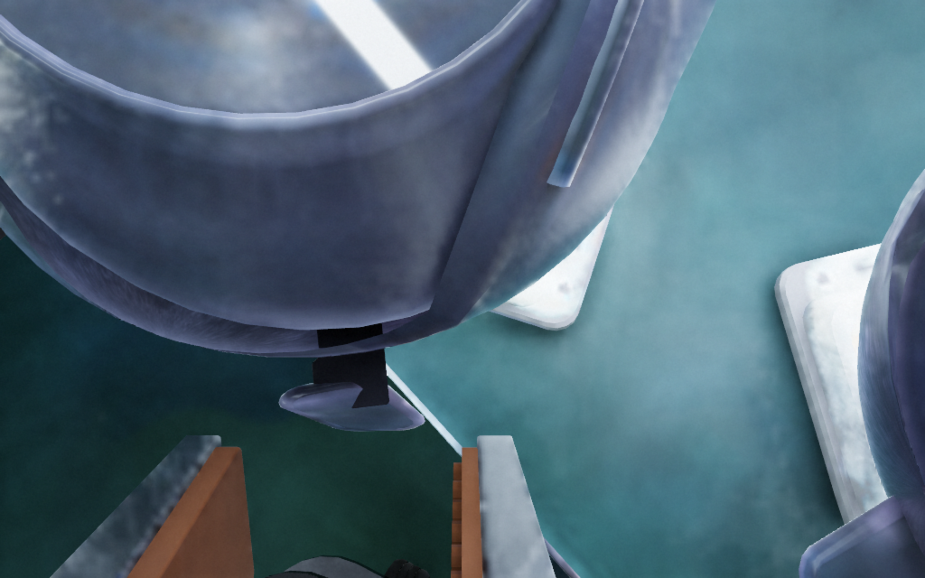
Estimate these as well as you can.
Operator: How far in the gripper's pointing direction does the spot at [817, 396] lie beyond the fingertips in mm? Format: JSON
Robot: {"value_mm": 97}
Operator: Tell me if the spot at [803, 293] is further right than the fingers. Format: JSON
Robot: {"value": true}
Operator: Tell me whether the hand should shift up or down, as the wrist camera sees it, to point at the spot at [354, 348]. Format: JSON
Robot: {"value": "up"}
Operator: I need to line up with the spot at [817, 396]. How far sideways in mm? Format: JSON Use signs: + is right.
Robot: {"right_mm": 113}
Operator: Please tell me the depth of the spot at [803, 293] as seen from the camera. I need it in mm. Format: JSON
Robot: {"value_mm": 197}
